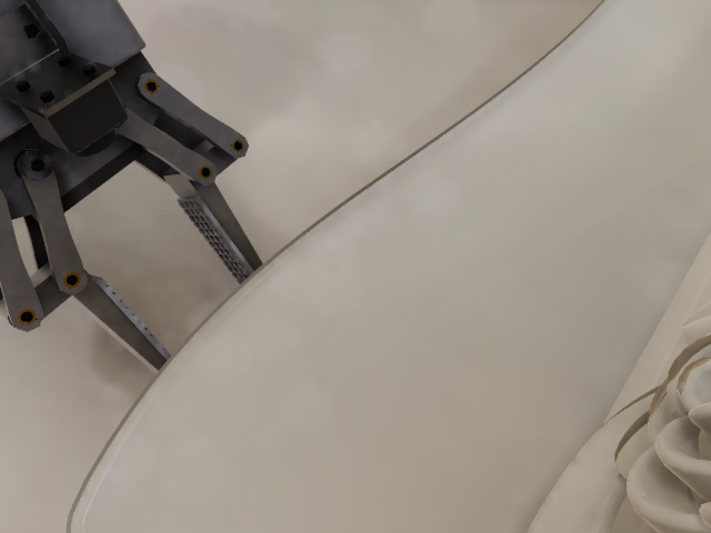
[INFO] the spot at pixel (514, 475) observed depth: 0.22 meters
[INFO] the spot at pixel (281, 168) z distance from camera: 0.36 meters
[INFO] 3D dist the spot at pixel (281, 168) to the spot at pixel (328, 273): 0.14 meters
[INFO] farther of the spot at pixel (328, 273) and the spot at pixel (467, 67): The spot at pixel (467, 67)
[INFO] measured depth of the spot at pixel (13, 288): 0.20 meters
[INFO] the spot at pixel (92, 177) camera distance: 0.22 meters
